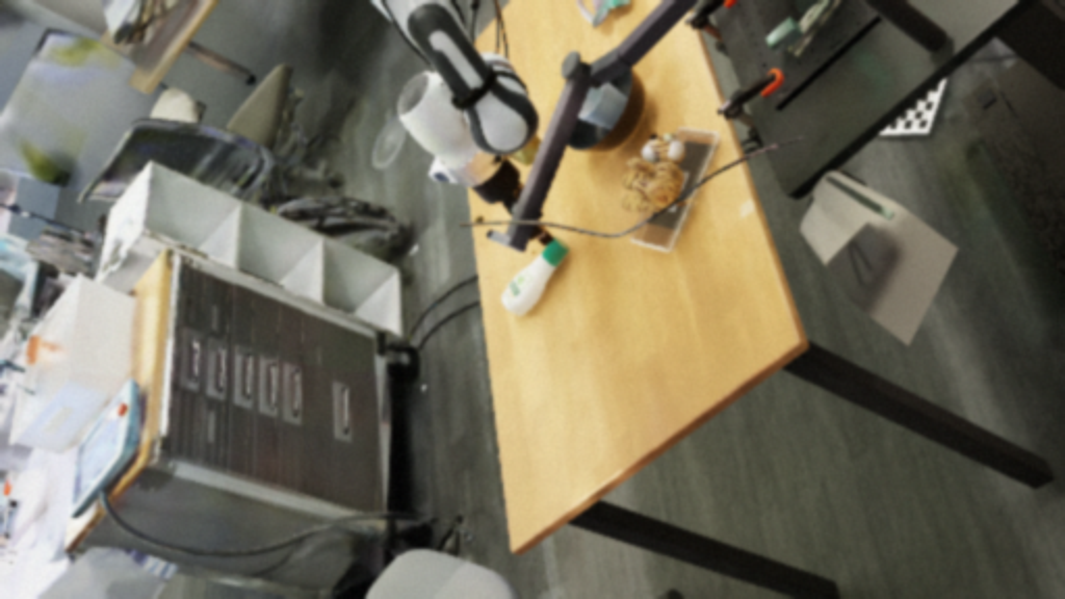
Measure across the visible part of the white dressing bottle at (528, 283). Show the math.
Actual span ≈ 15.1 cm
Edge pixels: (510, 311), (559, 238)
Span in pixels = √((559 - 510)² + (311 - 238)²) = 88 px
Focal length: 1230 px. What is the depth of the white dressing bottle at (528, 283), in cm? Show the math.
Depth = focal length × actual span / span in pixels = 1230 × 15.1 / 88 = 211.1 cm
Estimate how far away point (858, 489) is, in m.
2.357
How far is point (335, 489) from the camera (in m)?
3.225
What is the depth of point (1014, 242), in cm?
227.5
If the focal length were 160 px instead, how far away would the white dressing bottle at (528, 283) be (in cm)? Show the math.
Depth = focal length × actual span / span in pixels = 160 × 15.1 / 88 = 27.5 cm
